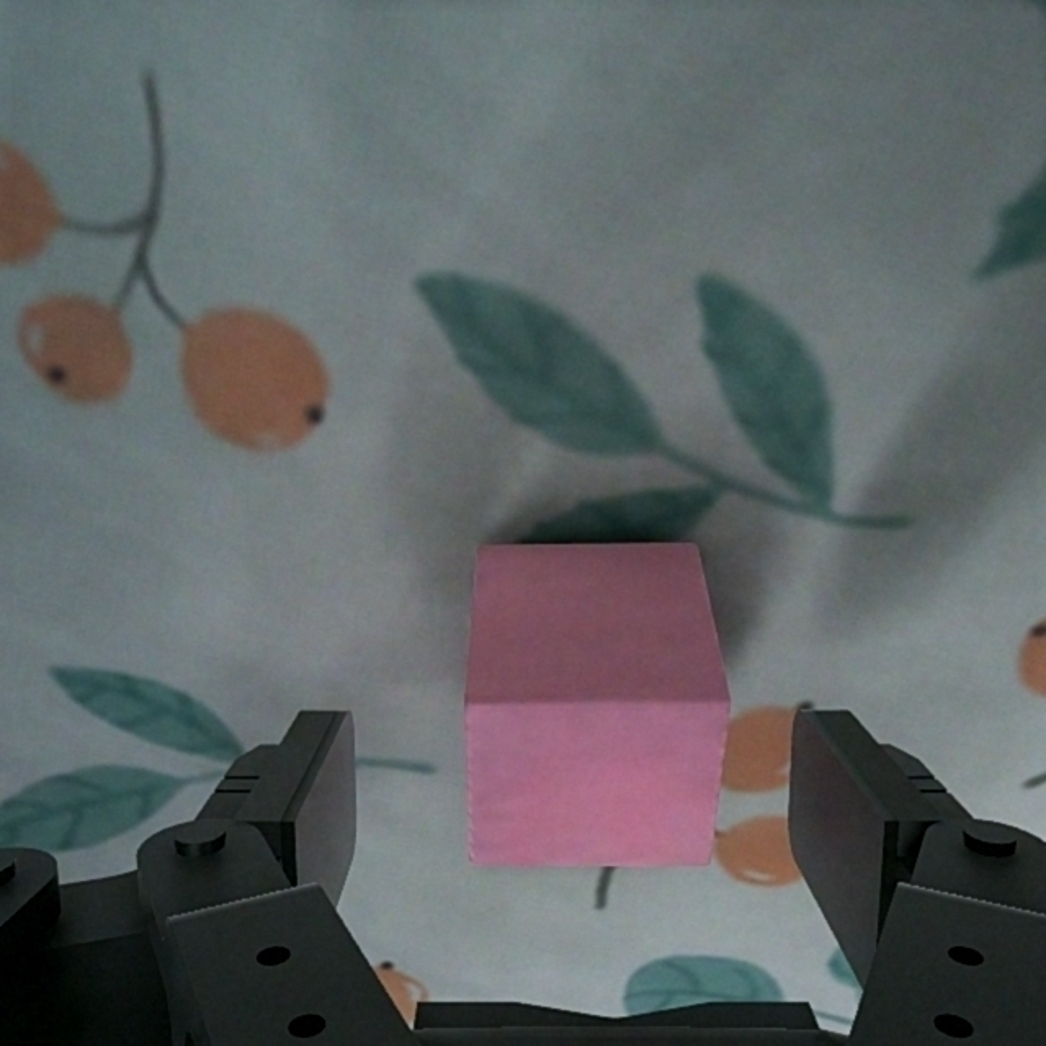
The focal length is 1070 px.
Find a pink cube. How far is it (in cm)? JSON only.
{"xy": [546, 716], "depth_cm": 14.0}
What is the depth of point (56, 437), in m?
0.159
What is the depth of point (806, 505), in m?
0.165
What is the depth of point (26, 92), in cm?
13.3
